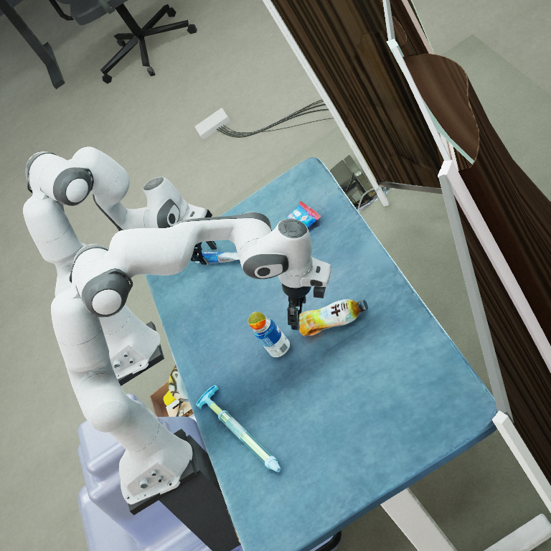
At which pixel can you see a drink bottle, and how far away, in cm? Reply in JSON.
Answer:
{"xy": [321, 317], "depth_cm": 294.0}

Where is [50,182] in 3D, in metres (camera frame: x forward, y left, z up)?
(2.870, 0.595, 0.246)

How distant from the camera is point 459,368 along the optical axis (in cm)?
265.5

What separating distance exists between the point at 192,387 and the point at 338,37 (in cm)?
131.9

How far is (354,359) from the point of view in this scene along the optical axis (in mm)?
2852

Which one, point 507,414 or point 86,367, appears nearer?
point 507,414

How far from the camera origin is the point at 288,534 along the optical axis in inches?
101.44

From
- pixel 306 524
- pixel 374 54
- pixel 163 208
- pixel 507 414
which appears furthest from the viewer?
pixel 374 54

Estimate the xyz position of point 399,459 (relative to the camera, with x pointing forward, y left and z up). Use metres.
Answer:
(2.560, -0.294, -0.434)

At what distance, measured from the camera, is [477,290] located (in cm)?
178.3

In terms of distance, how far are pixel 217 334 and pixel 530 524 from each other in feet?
3.442

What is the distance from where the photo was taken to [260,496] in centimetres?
269.9

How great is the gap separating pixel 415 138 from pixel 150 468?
163.7 cm

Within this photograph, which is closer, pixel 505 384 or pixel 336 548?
pixel 505 384

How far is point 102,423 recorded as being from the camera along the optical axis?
261.3cm

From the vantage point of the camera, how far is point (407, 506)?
2.813 m

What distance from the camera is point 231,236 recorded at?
2.693m

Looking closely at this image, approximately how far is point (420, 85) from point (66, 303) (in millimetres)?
955
